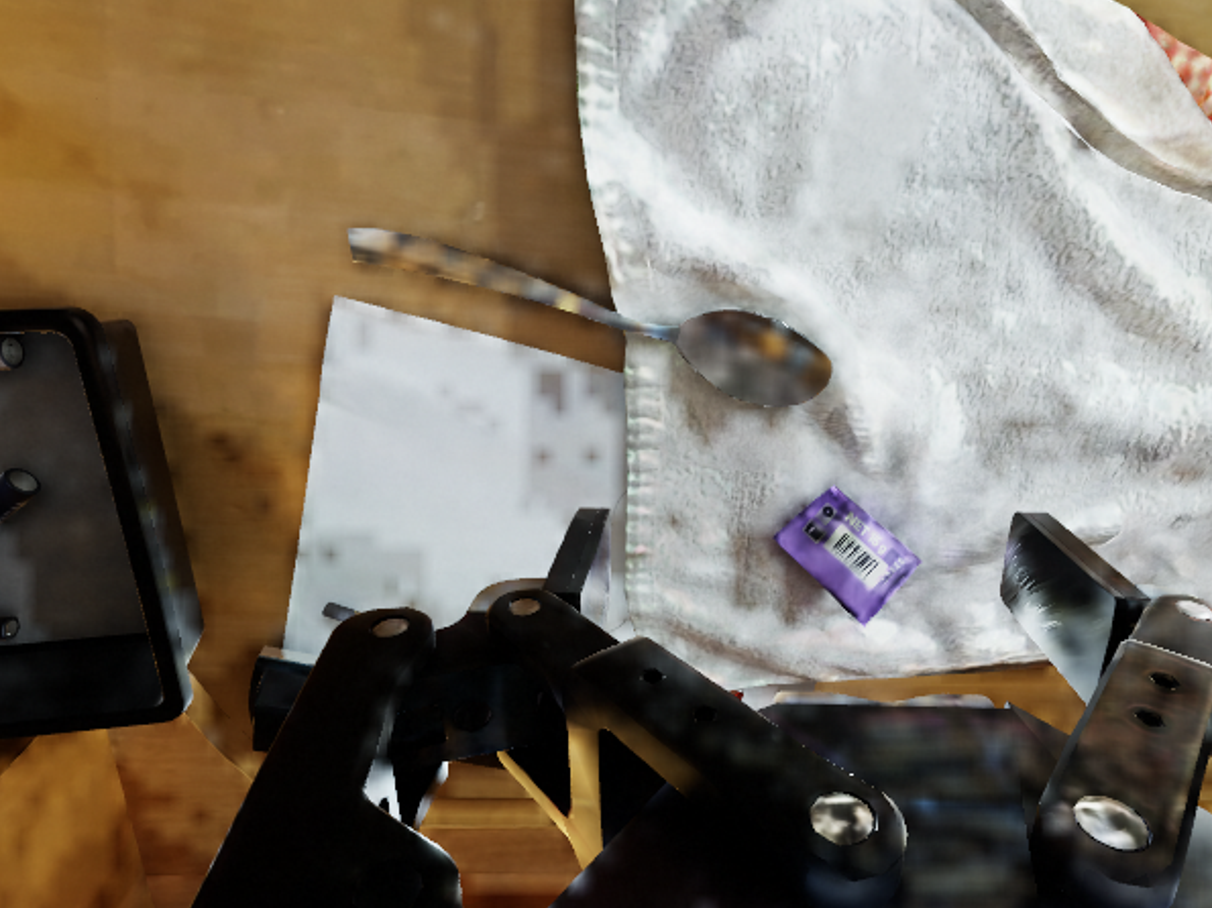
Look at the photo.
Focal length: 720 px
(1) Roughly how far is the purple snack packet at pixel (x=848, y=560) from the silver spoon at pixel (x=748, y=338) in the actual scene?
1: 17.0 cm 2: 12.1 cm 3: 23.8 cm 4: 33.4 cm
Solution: 2
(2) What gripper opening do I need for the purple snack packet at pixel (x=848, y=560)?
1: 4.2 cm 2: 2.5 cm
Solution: 1
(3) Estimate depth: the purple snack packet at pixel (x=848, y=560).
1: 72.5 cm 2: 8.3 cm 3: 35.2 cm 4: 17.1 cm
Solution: 3
